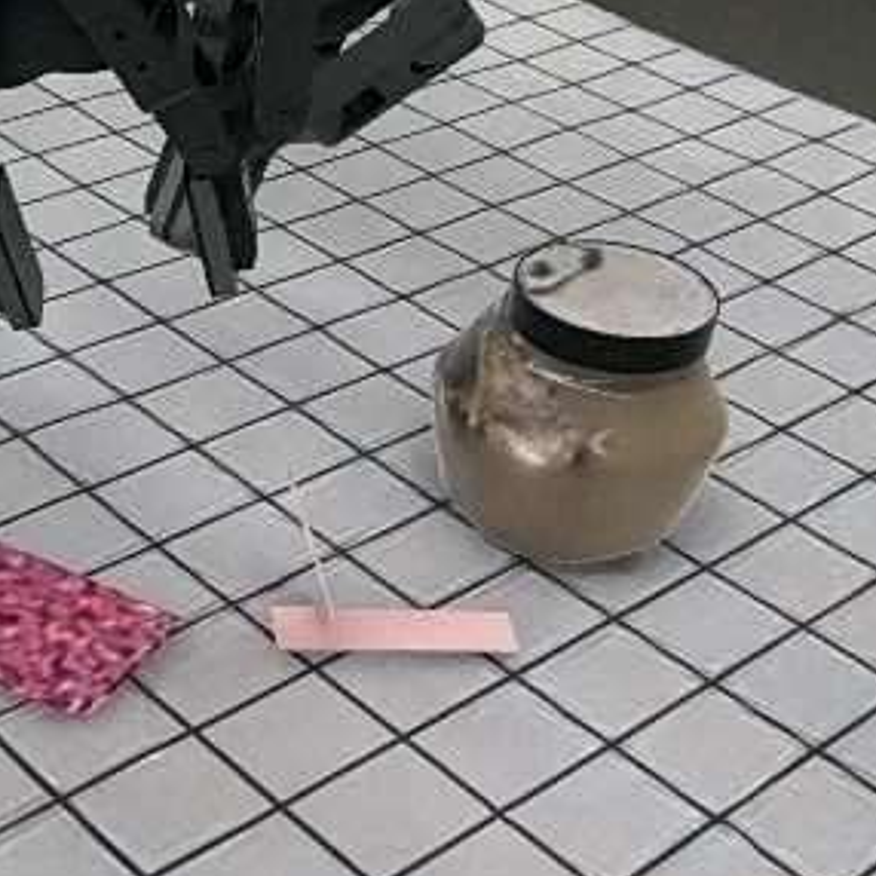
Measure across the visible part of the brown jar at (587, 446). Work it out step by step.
Physical size ≈ 9.0 cm
Edge pixels: (432, 393), (700, 485)
Size in the image = sqrt((700 - 432)^2 + (485 - 393)^2) = 283 px
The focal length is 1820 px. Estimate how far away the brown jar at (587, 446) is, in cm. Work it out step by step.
Distance = focal length * physical size / size in the image = 1820 * 9.0 / 283 = 57.9 cm
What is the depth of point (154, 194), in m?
0.550
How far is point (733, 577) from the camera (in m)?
0.595
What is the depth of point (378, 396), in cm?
67.1
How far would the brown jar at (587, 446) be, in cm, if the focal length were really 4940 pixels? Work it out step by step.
Distance = focal length * physical size / size in the image = 4940 * 9.0 / 283 = 157.1 cm
